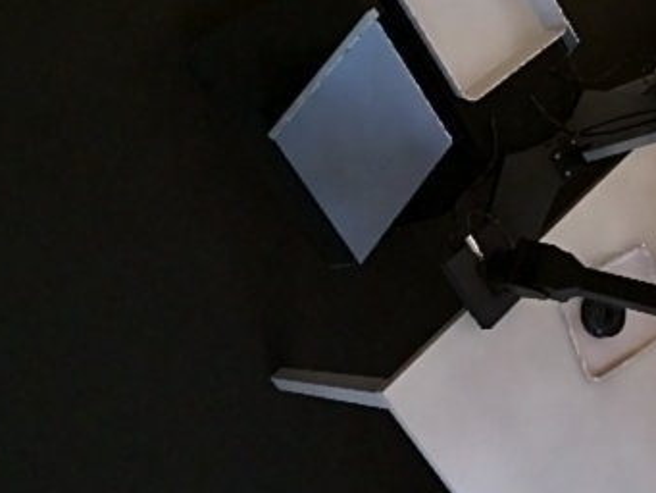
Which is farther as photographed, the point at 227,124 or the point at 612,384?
the point at 227,124

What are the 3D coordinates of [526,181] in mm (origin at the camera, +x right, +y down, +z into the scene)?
(364, -119, 1362)

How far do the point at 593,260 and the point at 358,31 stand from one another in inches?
24.46

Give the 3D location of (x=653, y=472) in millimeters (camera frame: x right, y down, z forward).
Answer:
(648, 451, 1446)

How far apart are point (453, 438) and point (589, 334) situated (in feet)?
1.16

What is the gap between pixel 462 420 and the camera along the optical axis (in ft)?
4.19

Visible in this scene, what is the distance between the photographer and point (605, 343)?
1.42 m

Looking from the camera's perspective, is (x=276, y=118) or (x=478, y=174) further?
(x=276, y=118)

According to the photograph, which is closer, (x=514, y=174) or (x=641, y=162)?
(x=514, y=174)

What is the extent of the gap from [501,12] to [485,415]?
0.74 m

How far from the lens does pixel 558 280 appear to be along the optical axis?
1149 millimetres

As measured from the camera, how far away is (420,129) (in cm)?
138.1

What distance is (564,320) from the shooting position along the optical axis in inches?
54.76

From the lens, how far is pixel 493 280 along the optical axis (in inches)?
49.06

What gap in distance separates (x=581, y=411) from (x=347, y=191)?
0.72m

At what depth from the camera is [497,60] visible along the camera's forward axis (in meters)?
1.39

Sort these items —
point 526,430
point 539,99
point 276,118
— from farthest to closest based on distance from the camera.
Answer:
1. point 276,118
2. point 539,99
3. point 526,430

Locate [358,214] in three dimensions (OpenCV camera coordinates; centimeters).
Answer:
(7.5, -7.4, 178.2)

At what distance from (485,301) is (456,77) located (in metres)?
0.40

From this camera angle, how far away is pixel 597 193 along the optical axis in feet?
4.78

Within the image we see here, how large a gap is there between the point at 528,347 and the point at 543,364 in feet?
0.16

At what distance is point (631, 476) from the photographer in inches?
55.98

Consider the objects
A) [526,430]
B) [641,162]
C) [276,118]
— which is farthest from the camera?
[276,118]
